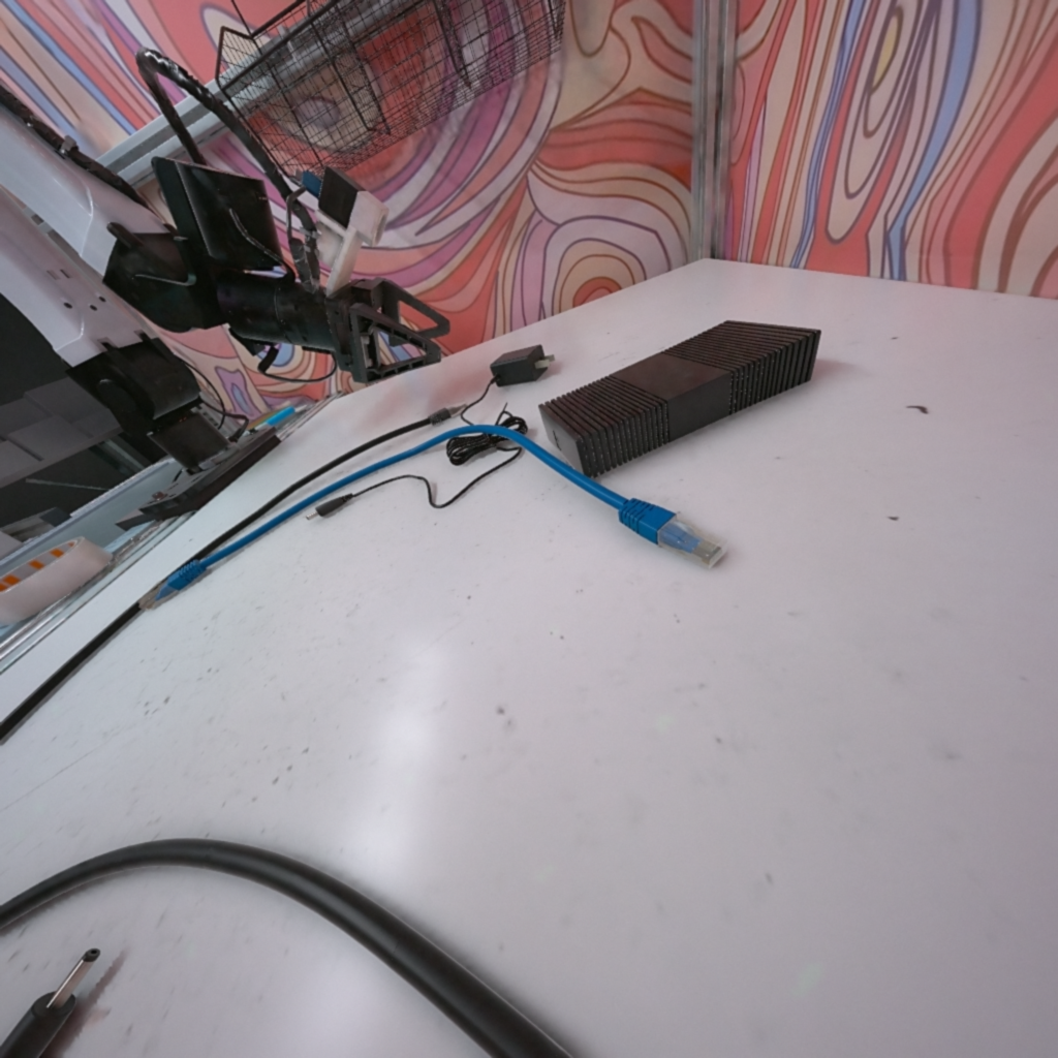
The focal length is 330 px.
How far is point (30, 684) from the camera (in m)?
0.219
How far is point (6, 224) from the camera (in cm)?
29.8
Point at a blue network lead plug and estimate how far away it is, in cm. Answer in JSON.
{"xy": [648, 518], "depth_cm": 13.5}
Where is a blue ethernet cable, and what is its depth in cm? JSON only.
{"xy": [598, 492], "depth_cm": 15.4}
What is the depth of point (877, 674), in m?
0.085
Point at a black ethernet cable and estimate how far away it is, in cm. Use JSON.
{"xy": [465, 1005], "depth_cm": 6.3}
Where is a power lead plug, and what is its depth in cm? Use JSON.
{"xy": [33, 1022], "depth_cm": 8.1}
